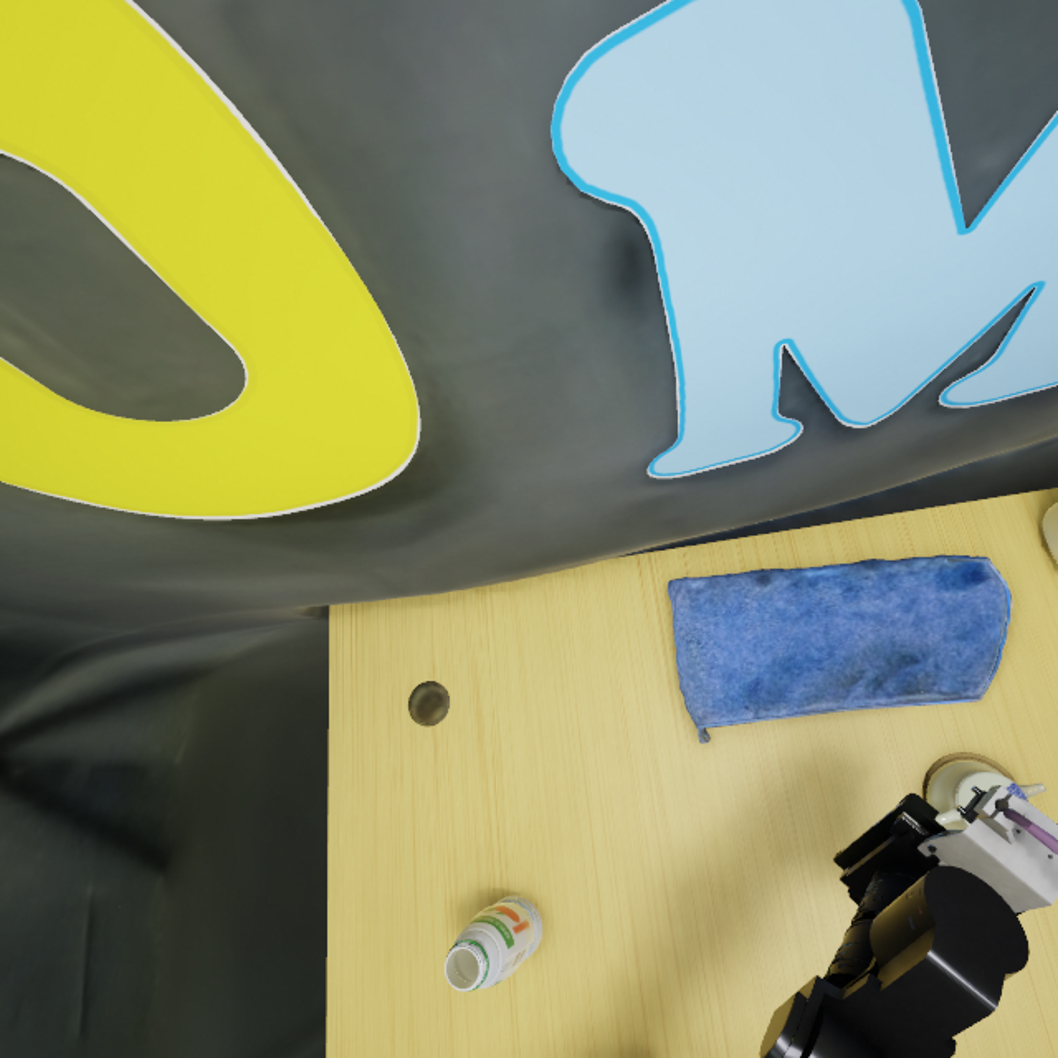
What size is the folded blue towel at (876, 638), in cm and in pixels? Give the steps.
Real size ≈ 37.5 cm
Edges: (676, 662), (1009, 623)
Apparent size = √((1009 − 676)² + (662 − 623)²) = 335 px
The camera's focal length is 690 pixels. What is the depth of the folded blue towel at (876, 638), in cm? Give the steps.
Distance from the camera = focal length × real size / apparent size = 690 × 37.5 / 335 = 77.2 cm
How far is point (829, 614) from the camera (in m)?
0.812
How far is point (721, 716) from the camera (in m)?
0.795
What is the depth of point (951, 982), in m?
0.351
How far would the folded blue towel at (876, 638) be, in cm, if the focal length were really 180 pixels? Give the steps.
Distance from the camera = focal length × real size / apparent size = 180 × 37.5 / 335 = 20.1 cm
